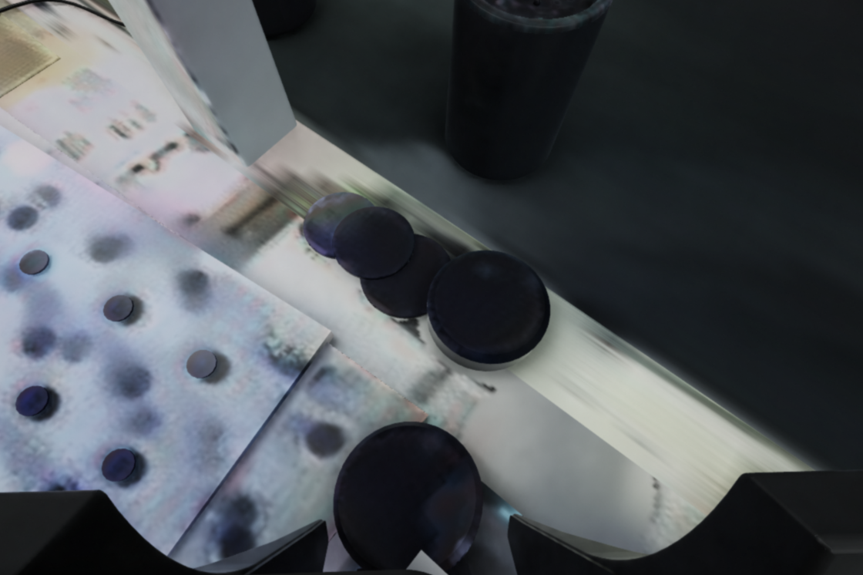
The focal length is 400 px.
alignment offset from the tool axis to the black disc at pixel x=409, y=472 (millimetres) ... left: 3 and up: 12
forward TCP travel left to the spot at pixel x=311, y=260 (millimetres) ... 107
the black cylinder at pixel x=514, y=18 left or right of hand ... right
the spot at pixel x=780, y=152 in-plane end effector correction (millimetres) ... right: 251 and up: 124
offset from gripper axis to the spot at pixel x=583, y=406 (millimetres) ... right: 79 and up: 17
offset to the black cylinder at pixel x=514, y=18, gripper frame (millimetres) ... right: 44, up: 177 and forward: 104
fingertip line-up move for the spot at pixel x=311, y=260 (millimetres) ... left: 54 and up: 73
